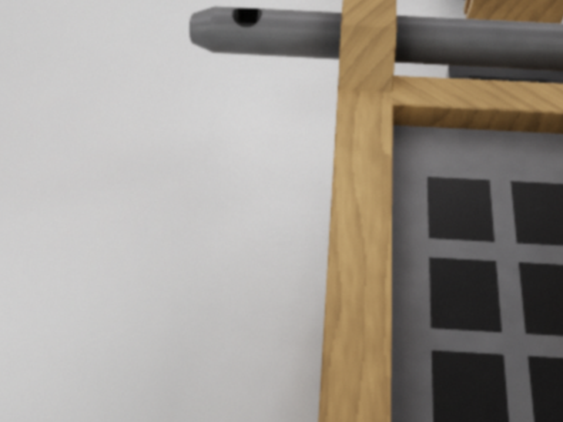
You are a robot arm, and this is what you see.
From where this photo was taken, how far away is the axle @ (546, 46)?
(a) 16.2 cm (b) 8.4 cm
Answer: (a)
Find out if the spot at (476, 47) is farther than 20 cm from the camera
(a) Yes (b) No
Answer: (b)
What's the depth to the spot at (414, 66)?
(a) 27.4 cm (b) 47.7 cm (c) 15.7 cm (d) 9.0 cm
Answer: (a)
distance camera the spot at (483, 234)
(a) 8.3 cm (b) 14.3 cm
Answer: (b)
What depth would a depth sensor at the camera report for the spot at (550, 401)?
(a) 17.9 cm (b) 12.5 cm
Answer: (b)
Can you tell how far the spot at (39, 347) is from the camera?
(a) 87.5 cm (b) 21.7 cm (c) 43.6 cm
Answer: (b)
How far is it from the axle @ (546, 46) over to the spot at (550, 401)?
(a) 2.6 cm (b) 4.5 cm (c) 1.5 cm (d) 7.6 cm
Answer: (d)
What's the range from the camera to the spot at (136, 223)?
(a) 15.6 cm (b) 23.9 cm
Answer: (b)
